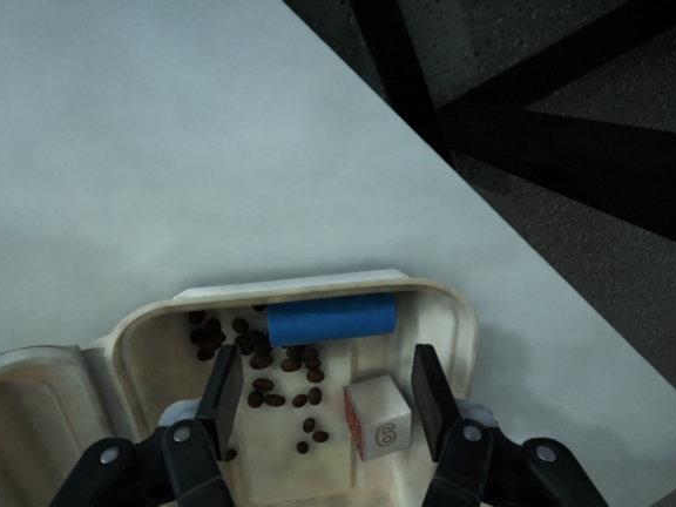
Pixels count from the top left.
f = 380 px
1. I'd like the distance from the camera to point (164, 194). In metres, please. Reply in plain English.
It's about 0.16 m away.
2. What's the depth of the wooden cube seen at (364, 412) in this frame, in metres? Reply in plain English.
Approximately 0.21 m.
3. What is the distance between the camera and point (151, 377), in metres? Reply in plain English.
Approximately 0.17 m.
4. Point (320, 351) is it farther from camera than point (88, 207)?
yep
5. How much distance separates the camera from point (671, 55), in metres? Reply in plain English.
It's 0.94 m away.
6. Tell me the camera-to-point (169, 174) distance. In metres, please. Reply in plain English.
Around 0.16 m.
